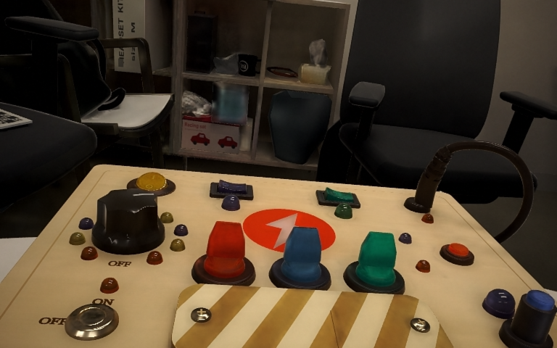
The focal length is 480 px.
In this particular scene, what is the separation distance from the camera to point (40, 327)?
0.13 m

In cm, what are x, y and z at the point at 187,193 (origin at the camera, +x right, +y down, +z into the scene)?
(-4.3, 1.0, 22.8)

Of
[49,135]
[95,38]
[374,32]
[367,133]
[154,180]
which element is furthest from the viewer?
[374,32]

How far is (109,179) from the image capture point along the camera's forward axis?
23.3cm

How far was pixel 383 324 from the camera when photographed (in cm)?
14.6

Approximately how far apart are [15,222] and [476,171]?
150.2cm

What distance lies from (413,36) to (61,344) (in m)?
1.57

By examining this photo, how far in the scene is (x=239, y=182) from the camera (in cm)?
24.9

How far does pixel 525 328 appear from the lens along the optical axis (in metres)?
0.15

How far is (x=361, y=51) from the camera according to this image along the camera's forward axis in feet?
4.96

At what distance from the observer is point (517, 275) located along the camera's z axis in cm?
19.2

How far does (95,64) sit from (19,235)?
2.032 feet

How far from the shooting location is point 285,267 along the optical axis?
0.555 ft

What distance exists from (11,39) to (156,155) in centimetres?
62.7

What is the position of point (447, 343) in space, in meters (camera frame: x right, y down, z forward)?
(0.050, 0.050, 0.141)

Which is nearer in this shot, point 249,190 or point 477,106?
point 249,190

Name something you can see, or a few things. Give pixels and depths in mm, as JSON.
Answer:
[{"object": "office chair", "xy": [33, 160], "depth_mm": 882}, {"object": "checked board", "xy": [11, 121], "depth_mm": 1023}, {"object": "busy board lead plug", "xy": [426, 187], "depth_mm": 237}]

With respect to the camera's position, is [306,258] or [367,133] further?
[367,133]
